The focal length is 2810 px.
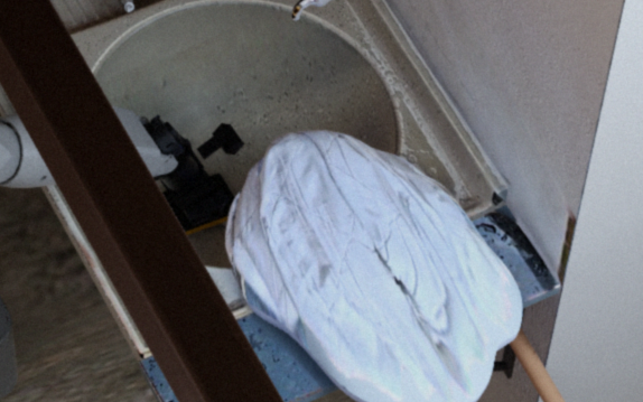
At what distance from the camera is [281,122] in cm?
442.9

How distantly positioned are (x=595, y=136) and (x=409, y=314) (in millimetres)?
385

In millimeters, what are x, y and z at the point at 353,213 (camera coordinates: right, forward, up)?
(45, 3966, -17)

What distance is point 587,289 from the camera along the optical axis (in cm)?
412.3

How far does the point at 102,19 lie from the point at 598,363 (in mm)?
941

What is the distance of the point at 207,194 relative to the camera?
172.41 inches

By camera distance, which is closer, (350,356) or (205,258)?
(350,356)

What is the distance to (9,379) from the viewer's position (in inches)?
192.86

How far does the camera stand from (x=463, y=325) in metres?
3.94

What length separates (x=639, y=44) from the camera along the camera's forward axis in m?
3.60

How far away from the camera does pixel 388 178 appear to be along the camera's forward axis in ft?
13.18

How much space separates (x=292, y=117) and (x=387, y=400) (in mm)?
674

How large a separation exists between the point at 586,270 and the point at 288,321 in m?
0.45

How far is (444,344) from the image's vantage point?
3.91 meters

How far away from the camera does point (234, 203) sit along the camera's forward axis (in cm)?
412.0

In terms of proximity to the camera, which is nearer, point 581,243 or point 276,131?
point 581,243

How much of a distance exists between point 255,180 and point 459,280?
1.094 feet

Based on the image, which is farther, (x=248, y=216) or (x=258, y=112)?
(x=258, y=112)

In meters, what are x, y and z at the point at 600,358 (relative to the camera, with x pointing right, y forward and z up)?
(0.434, 4.356, -0.245)

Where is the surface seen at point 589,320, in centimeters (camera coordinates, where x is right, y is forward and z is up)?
(40.3, 421.8, -18.0)

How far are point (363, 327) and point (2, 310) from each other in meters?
1.08
